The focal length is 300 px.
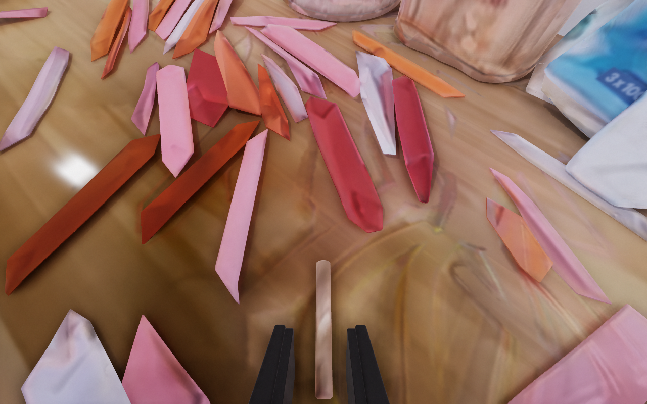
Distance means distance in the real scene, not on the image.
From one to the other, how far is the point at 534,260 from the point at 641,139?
3.43 inches

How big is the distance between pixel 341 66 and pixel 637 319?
0.688 ft

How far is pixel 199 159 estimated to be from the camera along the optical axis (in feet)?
0.566

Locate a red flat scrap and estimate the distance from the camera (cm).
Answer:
(206, 79), 20.6 cm

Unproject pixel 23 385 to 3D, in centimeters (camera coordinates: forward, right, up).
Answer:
(11.6, -11.8, -7.2)

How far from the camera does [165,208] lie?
15.6 centimetres

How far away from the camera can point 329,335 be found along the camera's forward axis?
0.408 feet

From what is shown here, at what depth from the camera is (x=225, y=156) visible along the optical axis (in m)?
0.173

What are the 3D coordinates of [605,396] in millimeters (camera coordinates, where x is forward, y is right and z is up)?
(117, 112, -77)

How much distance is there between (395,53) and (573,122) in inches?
4.89

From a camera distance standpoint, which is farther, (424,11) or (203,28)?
(203,28)

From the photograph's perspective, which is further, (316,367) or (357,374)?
(316,367)

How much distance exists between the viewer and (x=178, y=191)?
0.160 metres

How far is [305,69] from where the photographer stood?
209 mm

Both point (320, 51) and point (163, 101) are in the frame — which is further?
point (320, 51)

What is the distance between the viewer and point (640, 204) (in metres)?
0.151

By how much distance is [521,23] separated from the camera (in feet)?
0.574

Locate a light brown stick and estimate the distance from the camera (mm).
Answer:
(322, 290), 132 mm

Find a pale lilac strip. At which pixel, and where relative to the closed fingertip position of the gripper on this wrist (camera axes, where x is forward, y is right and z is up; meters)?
[57, 58], offset (0.104, -0.195, 0.164)

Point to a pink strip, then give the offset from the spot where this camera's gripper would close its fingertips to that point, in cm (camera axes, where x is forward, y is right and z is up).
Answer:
(254, 161), offset (5.8, -3.9, 8.1)

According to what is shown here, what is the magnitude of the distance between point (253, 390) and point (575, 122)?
0.724 feet
